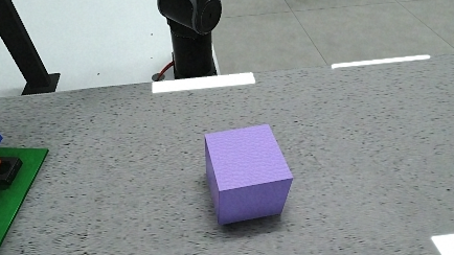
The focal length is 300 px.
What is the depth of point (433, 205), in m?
0.276
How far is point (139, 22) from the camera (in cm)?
73.3
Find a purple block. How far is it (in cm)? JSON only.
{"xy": [246, 162], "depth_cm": 24.6}
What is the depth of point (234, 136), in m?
0.266
